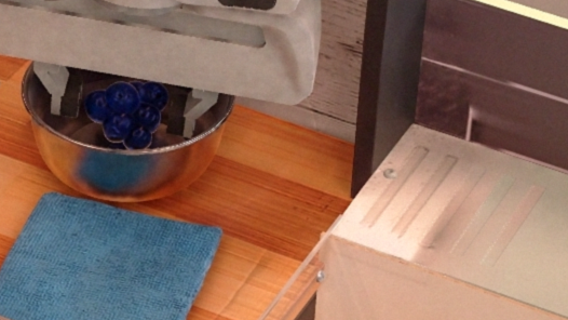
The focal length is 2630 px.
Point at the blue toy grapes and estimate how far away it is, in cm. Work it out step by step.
Location: (120, 118)
Edges: (87, 115), (160, 115)
Apparent span = 160 − 87 = 73 px
Real span ≈ 4.1 cm
Distance from the camera = focal length × real span / apparent span = 2630 × 4.1 / 73 = 147.7 cm
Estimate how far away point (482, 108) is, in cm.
143.9
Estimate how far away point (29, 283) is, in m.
1.356
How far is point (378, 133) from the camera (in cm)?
141.0
